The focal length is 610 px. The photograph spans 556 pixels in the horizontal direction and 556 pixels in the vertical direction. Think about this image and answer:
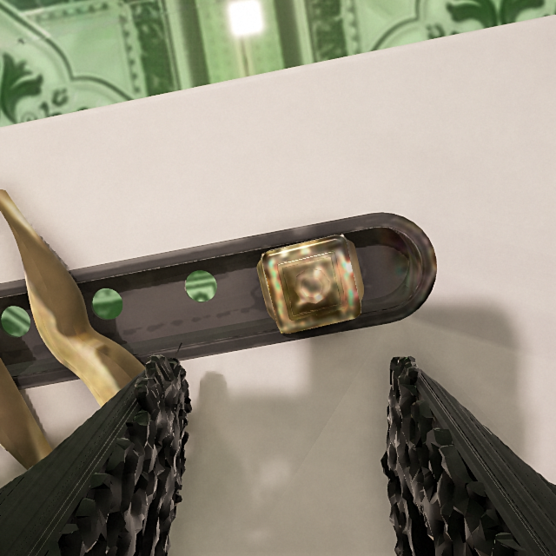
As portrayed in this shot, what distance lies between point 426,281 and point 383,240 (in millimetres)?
17

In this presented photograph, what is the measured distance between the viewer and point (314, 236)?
0.402 feet

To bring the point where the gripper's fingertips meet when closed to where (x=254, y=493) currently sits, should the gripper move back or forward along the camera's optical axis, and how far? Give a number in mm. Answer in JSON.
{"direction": "forward", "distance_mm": 32}

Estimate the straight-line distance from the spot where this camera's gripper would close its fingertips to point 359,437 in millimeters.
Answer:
37

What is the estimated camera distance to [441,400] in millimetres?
80

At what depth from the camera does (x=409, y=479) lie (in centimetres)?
8.2

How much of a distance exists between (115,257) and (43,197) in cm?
1.9

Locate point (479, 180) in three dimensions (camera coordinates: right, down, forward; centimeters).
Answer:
(4.0, -1.9, 12.1)

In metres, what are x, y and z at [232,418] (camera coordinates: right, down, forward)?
(-0.010, 0.030, 0.129)

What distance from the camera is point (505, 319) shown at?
0.125 metres

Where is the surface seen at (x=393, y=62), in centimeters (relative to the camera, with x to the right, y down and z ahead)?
(2.2, -4.2, 11.9)

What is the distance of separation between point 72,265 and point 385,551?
0.296ft

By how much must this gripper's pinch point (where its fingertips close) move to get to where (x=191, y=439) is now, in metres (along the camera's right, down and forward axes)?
(-0.020, 0.016, 0.031)

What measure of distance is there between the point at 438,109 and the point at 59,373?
94mm

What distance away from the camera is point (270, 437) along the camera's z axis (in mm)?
130

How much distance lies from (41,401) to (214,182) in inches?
2.34

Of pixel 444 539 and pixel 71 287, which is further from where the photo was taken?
pixel 71 287

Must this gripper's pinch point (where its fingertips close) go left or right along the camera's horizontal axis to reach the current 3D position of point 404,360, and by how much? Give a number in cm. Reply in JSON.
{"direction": "right", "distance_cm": 1.7}

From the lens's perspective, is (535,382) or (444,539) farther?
(535,382)

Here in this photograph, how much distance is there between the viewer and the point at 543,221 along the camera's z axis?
122 mm

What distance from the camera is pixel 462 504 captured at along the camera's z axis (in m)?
0.062

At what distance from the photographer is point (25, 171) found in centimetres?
12.3

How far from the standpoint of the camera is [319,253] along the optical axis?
114 mm

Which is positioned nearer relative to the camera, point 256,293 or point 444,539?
point 444,539

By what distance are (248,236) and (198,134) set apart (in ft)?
0.074
